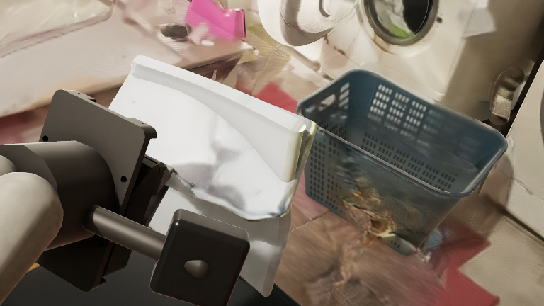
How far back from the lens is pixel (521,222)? about 1.81 metres
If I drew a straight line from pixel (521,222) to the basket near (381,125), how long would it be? about 0.54 metres
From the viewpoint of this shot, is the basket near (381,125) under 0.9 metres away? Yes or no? no
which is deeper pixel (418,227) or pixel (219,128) pixel (418,227)
